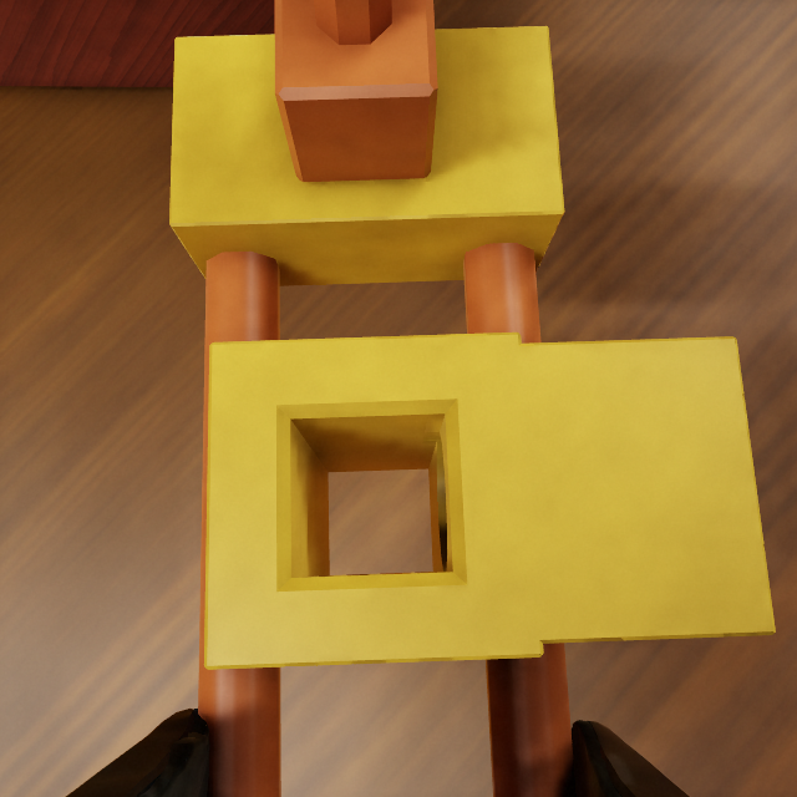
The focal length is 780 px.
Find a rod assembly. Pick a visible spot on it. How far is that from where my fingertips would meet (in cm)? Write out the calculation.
Where the fingertips would meet: pixel (391, 769), depth ~ 9.0 cm
Rod assembly: pixel (659, 543), depth ~ 6.2 cm
Ahead = object depth - fingertip depth = 6.2 - 9.0 = -2.8 cm
Right of the fingertips ~ 2.1 cm
Down from the fingertips ~ -3.1 cm
Total distance = sqrt(ahead**2 + right**2 + down**2) = sqrt((-2.8)**2 + 2.1**2 + (-3.1)**2) = 4.7 cm
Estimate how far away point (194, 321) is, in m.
0.19
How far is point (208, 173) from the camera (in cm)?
8.8
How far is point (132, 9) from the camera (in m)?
0.17
